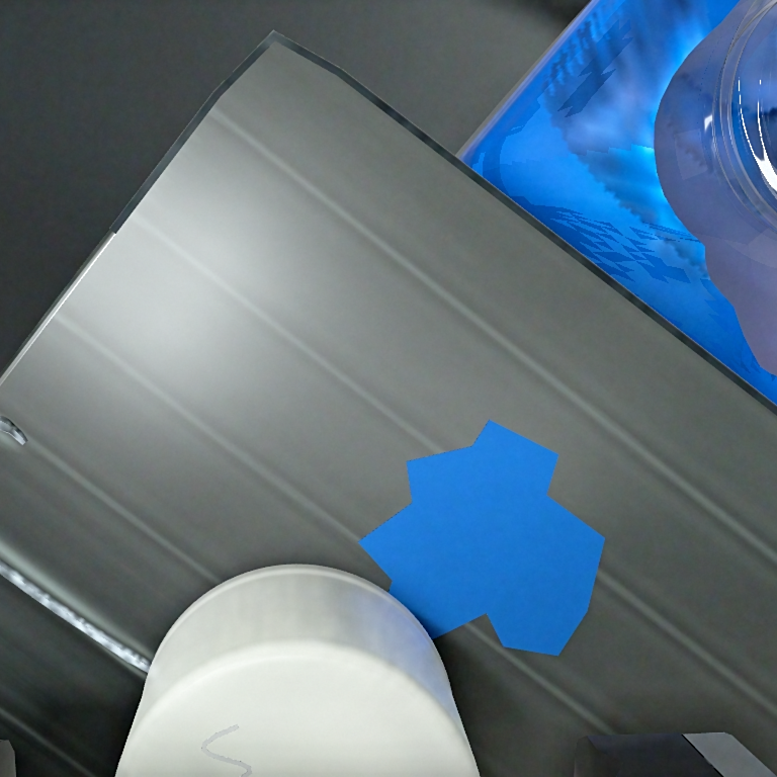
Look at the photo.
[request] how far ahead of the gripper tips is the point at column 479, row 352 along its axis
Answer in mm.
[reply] Roughly 20 mm
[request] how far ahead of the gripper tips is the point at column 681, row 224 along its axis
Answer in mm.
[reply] Roughly 25 mm
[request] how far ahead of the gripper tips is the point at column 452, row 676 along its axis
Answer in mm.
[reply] Roughly 20 mm
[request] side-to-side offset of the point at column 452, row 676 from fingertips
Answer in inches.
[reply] 0.8 in to the right
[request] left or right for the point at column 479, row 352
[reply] Right
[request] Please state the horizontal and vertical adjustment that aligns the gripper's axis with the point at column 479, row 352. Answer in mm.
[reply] 23 mm to the right / 47 mm up
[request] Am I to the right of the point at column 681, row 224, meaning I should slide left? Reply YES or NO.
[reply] NO
